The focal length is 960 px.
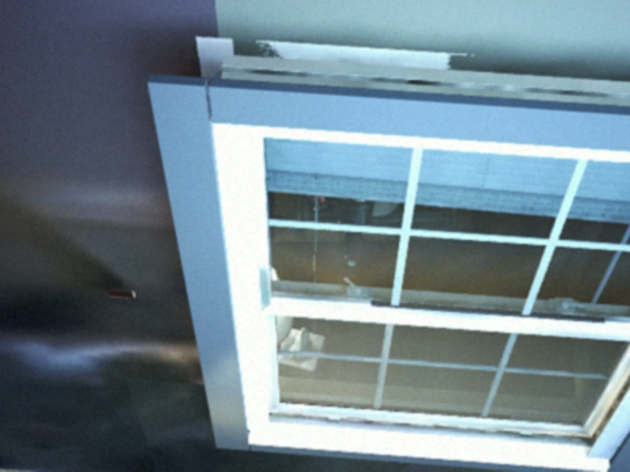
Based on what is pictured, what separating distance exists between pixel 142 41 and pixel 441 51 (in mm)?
476

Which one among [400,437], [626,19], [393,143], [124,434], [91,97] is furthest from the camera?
[124,434]

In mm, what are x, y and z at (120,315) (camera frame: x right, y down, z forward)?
(-459, 187, 2275)

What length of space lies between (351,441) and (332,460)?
487 millimetres

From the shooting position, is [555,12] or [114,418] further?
[114,418]

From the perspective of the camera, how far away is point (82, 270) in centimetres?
212.5

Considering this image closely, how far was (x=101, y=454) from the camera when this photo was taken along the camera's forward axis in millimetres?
3006

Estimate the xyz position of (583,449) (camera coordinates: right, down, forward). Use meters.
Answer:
(0.682, 0.542, 2.433)

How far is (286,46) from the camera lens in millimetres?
1523

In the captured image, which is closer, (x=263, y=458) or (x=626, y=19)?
(x=626, y=19)

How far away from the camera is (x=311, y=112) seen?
1.436 m

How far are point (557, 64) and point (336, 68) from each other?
34.7 centimetres

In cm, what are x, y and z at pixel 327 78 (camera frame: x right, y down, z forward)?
(2.0, -25.2, 153.3)

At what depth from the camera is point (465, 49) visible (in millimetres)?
1496

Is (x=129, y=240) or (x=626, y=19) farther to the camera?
(x=129, y=240)

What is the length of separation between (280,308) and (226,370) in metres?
0.268

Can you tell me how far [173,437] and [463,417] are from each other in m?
0.911

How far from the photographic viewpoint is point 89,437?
2.900 m

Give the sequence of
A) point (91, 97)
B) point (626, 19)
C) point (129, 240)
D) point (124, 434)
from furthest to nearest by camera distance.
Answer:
point (124, 434) → point (129, 240) → point (91, 97) → point (626, 19)

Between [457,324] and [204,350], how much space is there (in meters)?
0.549

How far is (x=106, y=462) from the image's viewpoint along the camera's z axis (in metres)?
3.057

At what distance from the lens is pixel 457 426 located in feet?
8.033

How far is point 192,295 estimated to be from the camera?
190.1 centimetres
